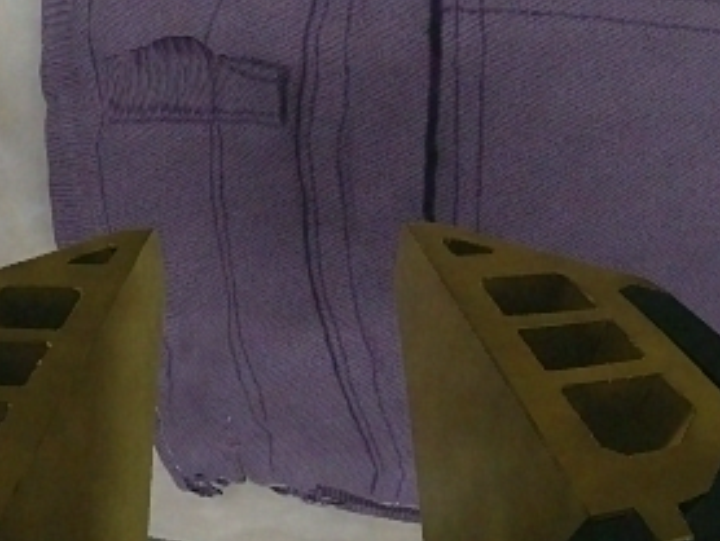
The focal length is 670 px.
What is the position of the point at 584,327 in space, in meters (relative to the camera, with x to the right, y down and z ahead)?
(0.023, 0.007, 0.068)

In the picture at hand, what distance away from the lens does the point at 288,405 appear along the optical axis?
20.3 centimetres

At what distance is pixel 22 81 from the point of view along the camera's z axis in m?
0.163

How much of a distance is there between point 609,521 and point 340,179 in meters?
0.130

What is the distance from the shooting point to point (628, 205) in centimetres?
16.2

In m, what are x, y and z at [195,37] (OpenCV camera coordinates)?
(-0.039, -0.055, 0.148)

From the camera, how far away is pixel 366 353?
0.190 m

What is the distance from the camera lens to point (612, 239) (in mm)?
167

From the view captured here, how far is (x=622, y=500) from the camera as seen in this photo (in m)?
0.043

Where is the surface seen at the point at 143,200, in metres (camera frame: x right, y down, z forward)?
(-0.058, -0.018, 0.170)

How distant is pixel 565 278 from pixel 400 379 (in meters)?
0.122

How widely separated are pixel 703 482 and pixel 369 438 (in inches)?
6.65

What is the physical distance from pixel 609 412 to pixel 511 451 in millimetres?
12

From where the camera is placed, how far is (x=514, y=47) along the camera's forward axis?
0.144 m

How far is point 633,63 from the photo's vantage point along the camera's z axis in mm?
143

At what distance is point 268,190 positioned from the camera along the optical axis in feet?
0.546

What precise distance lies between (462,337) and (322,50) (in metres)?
0.098
